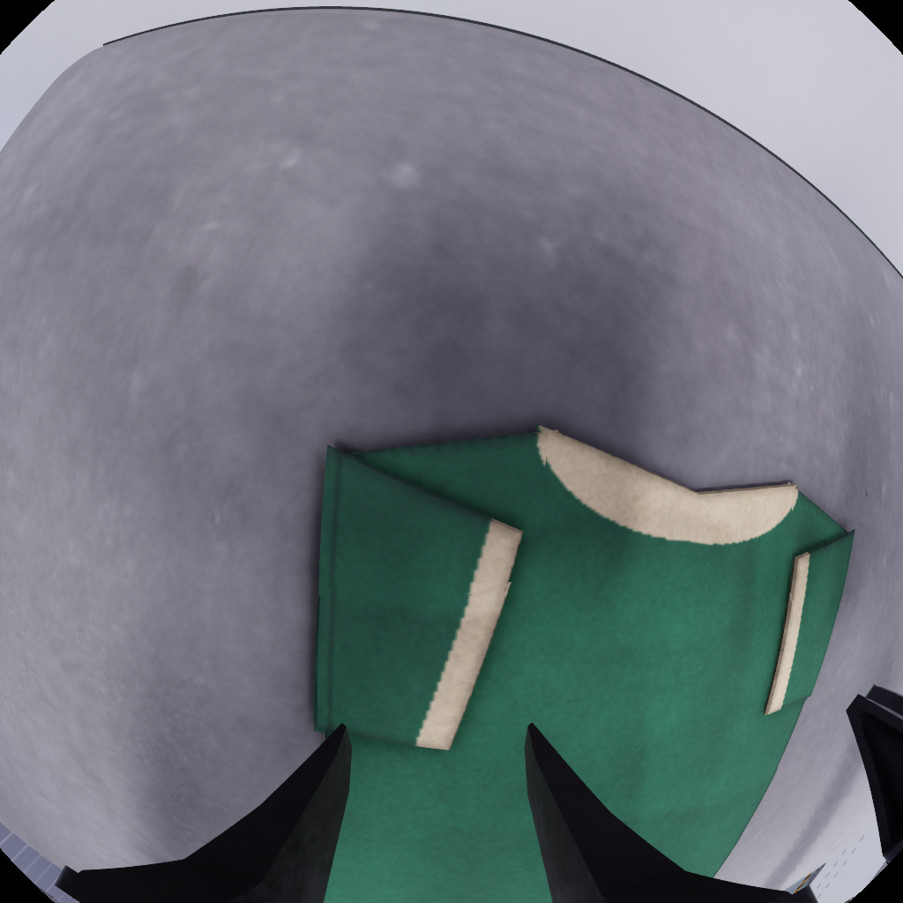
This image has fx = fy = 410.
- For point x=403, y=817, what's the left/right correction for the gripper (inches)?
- Left: 0.8 in
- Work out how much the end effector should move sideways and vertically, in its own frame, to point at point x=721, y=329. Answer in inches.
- Right: 6.0 in, up: 4.7 in
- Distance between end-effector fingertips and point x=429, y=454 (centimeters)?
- 10.3 cm
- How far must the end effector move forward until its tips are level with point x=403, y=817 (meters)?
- 0.028 m
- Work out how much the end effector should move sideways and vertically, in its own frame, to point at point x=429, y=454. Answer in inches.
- Left: 0.2 in, up: 2.4 in
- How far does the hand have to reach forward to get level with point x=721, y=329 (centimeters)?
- 12.7 cm
